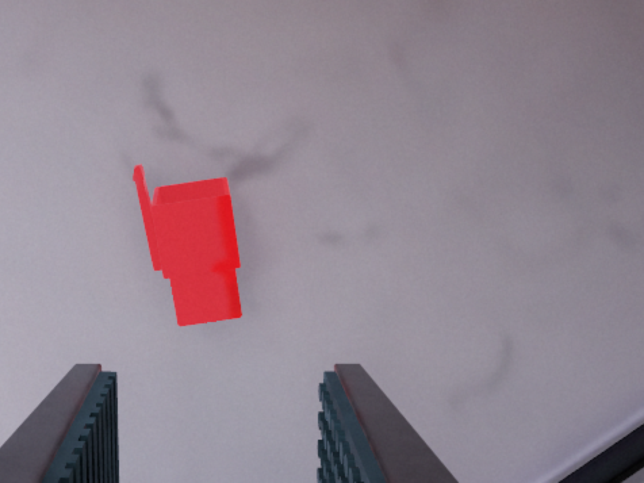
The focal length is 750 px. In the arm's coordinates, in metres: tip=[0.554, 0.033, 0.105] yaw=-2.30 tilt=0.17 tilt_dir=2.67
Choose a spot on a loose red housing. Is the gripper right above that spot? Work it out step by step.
Loose red housing: pixel (175, 221)
Going straight down, the gripper lands at: (210, 313)
Offset right in the picture: about -0.008 m
Offset up in the picture: about 0.029 m
Picture right, in the arm's axes = (cos(yaw), sin(yaw)) = (cos(-2.30), sin(-2.30)) = (-0.666, -0.746)
Picture up, in the arm's axes = (-sin(yaw), cos(yaw)) = (0.746, -0.666)
Move = offset right * picture right + offset up * picture up = -0.008 * (-0.666, -0.746) + 0.029 * (0.746, -0.666) = (0.027, -0.013) m
Target = tip + move = (0.554, 0.033) + (0.027, -0.013) = (0.581, 0.020) m
Distance to move = sqrt(0.027^2 + (-0.013)^2) = 0.030 m
Lined up (within 0.02 m)? 0.030 >= 0.02, so no
